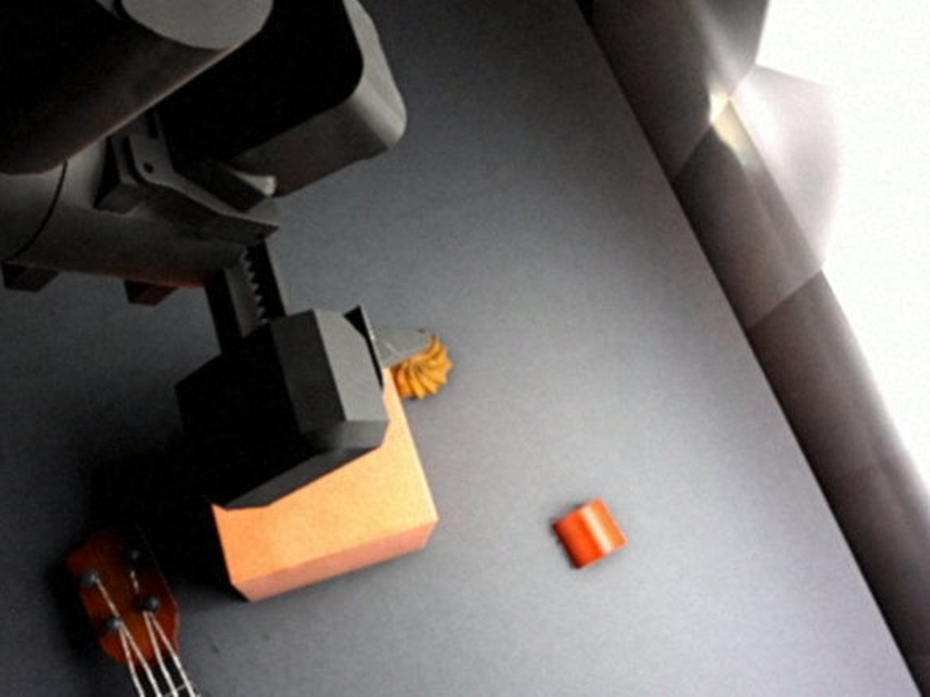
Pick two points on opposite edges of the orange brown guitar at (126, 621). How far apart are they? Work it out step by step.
Actual size ≈ 4.2 cm
Opposite edges: (96, 634), (173, 602)
Size in pixels = √((173 - 96)² + (634 - 602)²) = 83 px
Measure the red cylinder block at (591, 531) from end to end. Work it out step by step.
Actual size ≈ 3.2 cm
Opposite edges: (563, 548), (612, 520)
Size in pixels = √((612 - 563)² + (548 - 520)²) = 56 px
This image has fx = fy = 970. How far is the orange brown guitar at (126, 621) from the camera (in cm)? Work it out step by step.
Depth = focal length · actual size / size in pixels = 970 · 4.2 / 83 = 49.1 cm
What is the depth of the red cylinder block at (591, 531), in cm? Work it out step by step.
Depth = focal length · actual size / size in pixels = 970 · 3.2 / 56 = 55.4 cm
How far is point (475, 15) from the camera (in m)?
0.685
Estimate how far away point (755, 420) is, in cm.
58.6
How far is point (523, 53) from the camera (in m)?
0.675
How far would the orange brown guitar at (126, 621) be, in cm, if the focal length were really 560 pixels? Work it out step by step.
Depth = focal length · actual size / size in pixels = 560 · 4.2 / 83 = 28.3 cm
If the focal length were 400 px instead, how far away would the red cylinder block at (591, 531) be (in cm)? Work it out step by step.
Depth = focal length · actual size / size in pixels = 400 · 3.2 / 56 = 22.9 cm
